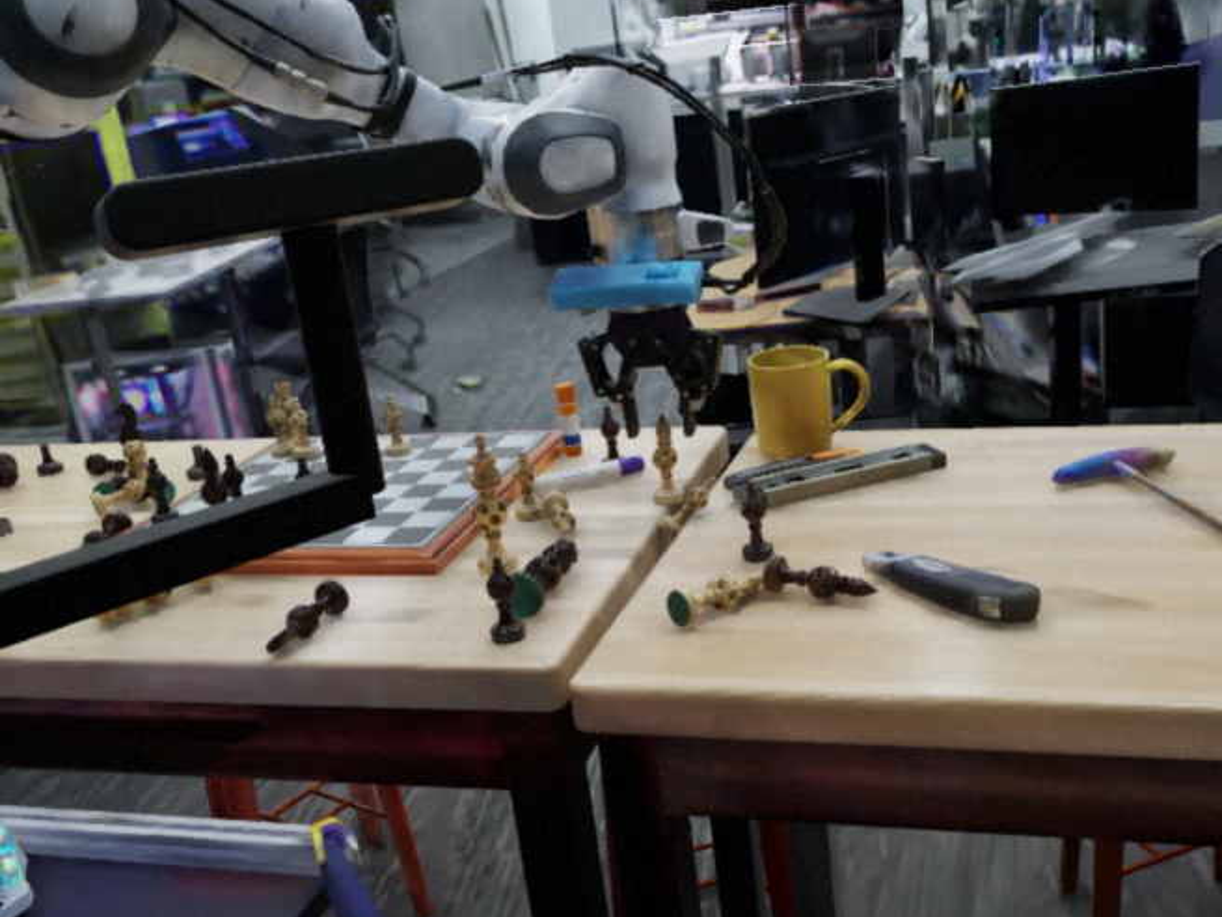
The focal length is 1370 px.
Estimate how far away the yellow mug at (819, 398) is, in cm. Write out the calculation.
True size ≈ 12.2 cm
Edges: (752, 407), (869, 392)
Apparent size = sqrt((869 - 752)^2 + (407 - 392)^2) = 118 px
Depth = focal length * true size / apparent size = 1370 * 12.2 / 118 = 141.6 cm
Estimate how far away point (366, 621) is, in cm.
113.9
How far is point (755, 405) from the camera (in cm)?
142.0
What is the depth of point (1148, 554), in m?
1.10
